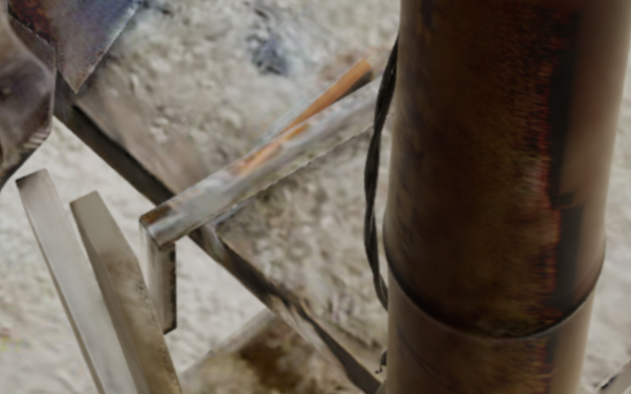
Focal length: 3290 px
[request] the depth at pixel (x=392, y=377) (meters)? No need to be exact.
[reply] About 1.4 m.
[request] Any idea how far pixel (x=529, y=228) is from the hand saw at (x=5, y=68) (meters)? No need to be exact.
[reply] About 0.6 m.
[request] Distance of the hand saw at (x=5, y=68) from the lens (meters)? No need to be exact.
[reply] About 1.7 m.
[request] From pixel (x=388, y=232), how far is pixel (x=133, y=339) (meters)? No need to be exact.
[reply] About 0.3 m.
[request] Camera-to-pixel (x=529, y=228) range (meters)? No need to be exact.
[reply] About 1.2 m.
